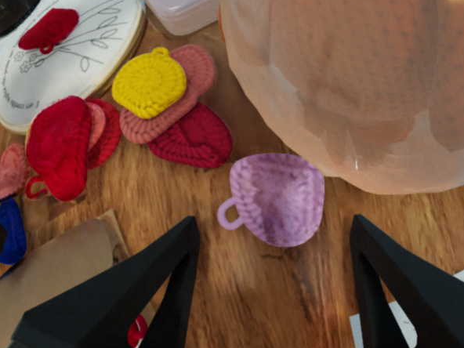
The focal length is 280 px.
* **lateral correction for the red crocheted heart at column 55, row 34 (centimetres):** left: 17.1
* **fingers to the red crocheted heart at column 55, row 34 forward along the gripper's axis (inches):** 3.9
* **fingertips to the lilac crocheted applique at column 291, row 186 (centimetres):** 2.6
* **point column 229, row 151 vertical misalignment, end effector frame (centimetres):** up: 1.1
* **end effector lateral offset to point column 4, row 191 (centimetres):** left: 17.7
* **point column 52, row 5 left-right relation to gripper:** left
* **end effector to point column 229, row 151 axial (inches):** 1.6
